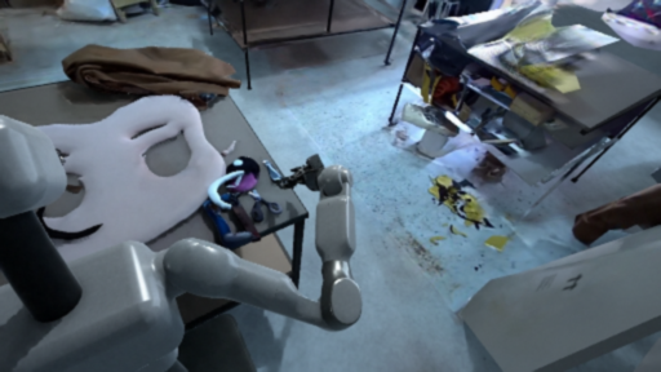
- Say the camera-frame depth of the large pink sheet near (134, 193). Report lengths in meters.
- About 1.15 m.
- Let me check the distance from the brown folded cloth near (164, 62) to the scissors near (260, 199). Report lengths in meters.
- About 0.96 m.
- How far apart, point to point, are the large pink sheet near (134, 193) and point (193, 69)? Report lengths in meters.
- About 0.76 m.
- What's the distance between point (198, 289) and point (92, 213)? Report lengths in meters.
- About 0.71 m.
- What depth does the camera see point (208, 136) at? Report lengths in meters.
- About 1.41 m.
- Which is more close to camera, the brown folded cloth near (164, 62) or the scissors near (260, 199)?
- The scissors.
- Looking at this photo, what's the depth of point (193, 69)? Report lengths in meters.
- About 1.60 m.
